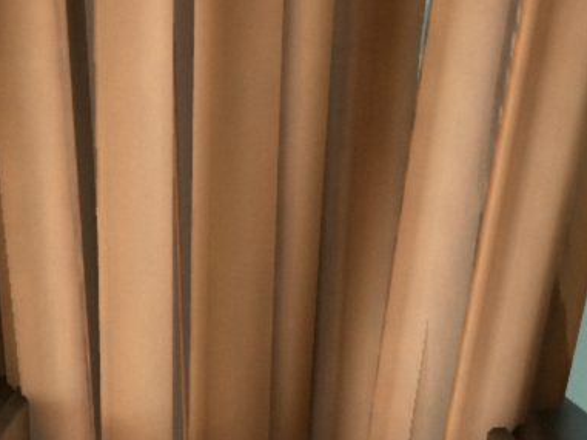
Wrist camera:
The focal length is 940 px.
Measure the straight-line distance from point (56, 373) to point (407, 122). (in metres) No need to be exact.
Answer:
0.03m
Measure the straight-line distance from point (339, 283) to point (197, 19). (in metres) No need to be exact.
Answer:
0.02m
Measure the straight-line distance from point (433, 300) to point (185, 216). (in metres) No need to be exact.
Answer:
0.02m
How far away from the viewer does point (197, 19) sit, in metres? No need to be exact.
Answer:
0.06m
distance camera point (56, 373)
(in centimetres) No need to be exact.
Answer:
6cm
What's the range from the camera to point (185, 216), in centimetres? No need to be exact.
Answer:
7cm
